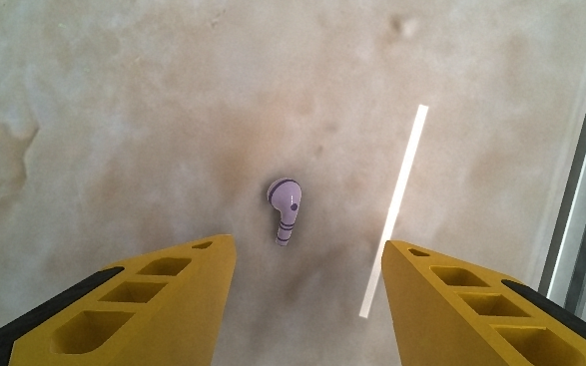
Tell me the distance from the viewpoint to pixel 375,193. About 12.3 cm.
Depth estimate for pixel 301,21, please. About 12.4 cm.
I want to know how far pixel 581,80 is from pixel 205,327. About 20.8 cm.
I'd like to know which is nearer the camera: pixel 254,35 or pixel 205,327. Pixel 205,327.
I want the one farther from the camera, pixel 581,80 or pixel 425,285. Pixel 581,80.
